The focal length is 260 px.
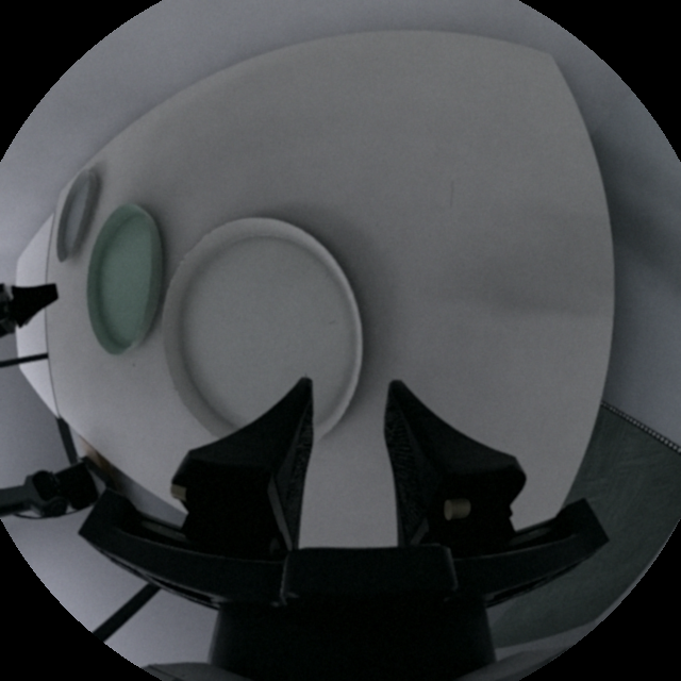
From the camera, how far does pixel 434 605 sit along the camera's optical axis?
23 mm

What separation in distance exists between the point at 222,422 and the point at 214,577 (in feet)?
0.698

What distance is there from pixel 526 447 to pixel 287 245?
24.4 cm

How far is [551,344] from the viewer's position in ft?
0.491

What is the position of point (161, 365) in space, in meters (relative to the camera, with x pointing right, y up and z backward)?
(-0.194, -0.027, -0.240)

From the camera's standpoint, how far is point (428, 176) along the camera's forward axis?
6.23 inches

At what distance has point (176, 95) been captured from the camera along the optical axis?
0.207 metres

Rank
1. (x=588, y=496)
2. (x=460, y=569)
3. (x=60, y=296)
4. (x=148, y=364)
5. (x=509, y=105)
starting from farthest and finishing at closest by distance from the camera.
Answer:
(x=588, y=496), (x=60, y=296), (x=148, y=364), (x=509, y=105), (x=460, y=569)

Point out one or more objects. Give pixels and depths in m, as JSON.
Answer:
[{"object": "green round dish", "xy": [120, 330], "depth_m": 0.255}, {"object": "grey round dish", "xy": [76, 214], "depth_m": 0.288}]

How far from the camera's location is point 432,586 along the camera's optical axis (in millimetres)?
18

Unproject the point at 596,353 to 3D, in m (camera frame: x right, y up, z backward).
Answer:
(0.201, -0.010, -0.138)

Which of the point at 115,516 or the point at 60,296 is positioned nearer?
the point at 115,516

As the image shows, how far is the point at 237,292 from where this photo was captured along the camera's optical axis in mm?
202

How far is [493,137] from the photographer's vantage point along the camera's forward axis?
139mm

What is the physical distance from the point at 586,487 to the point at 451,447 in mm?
1490

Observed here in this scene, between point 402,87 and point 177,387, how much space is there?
0.337 metres

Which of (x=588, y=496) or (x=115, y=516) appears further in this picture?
(x=588, y=496)

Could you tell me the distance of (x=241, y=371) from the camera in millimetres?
210
